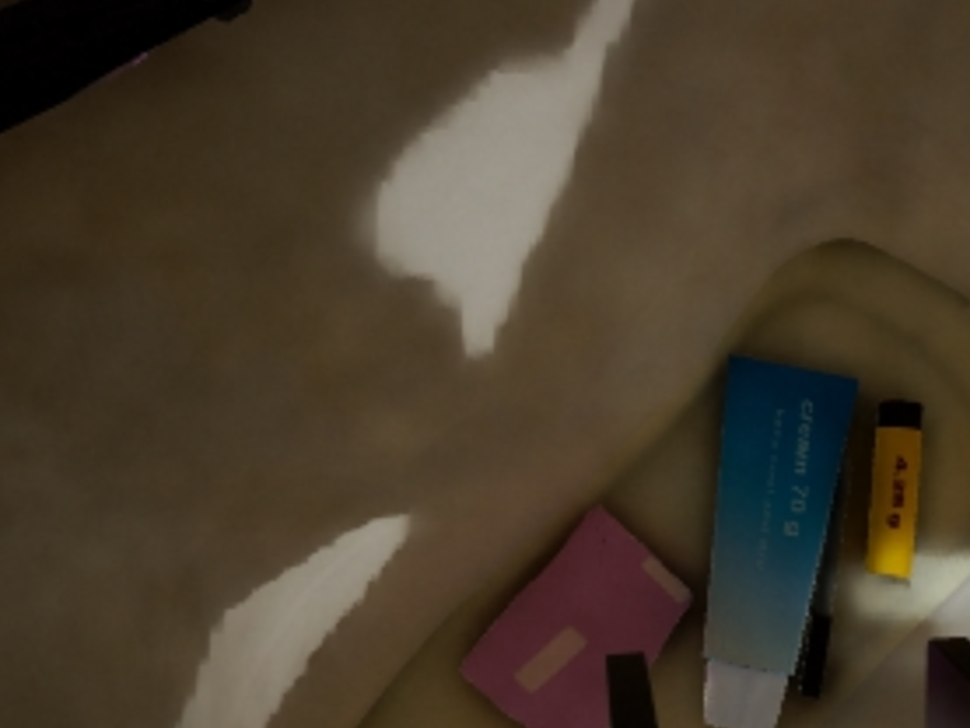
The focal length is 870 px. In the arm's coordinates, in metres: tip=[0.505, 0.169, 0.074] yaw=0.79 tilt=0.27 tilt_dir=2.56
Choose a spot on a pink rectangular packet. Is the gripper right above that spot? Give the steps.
Pink rectangular packet: pixel (551, 645)
Spot straight below the gripper: (719, 614)
Gap right in the image ≈ -0.060 m
Gap up in the image ≈ -0.010 m
Image right, in the arm's axes = (cos(yaw), sin(yaw)) = (cos(0.79), sin(0.79)) = (0.704, 0.710)
Image up, in the arm's axes = (-sin(yaw), cos(yaw)) = (-0.710, 0.704)
Move = gap right × image right + gap up × image up = -0.060 × (0.704, 0.710) + (-0.010) × (-0.710, 0.704) = (-0.035, -0.050) m
Goal = tip + move = (0.505, 0.169) + (-0.035, -0.050) = (0.470, 0.119) m
Distance to move = √((-0.035)² + (-0.050)²) = 0.061 m
Lined up (within 0.02 m)? 0.061 ≥ 0.02, so no
